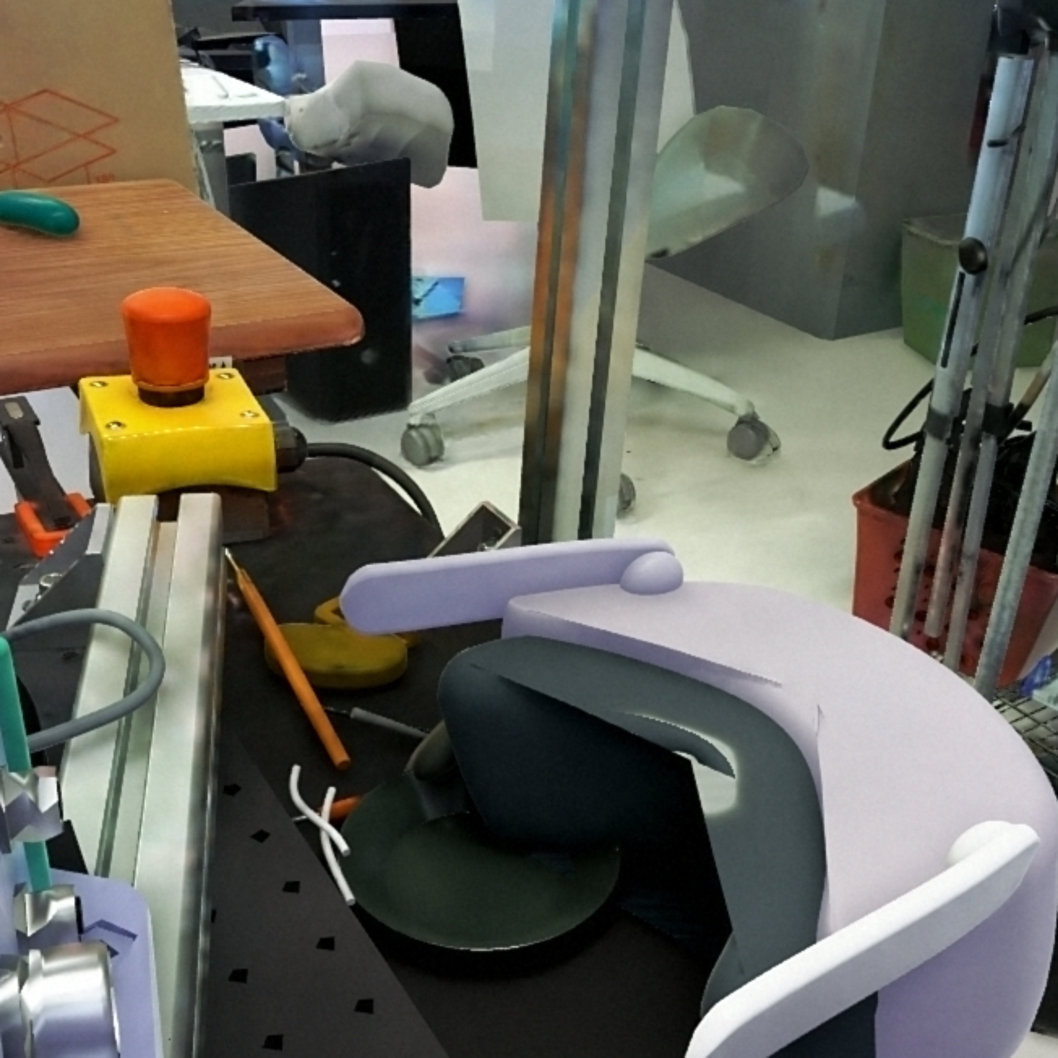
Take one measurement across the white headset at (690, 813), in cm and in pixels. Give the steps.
True span: about 22.3 cm
Edge pixels: (350, 576), (1020, 1044)
Span in the image = sqrt((1020 - 350)^2 + (1044 - 576)^2) = 817 px
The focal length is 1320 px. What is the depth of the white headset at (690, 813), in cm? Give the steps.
Depth = focal length * true span / span in the image = 1320 * 22.3 / 817 = 36.0 cm
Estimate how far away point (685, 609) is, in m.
0.41
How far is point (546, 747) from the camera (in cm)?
39.5
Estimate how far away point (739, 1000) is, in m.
0.26
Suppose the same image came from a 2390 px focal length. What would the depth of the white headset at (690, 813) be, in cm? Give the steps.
Depth = focal length * true span / span in the image = 2390 * 22.3 / 817 = 65.2 cm
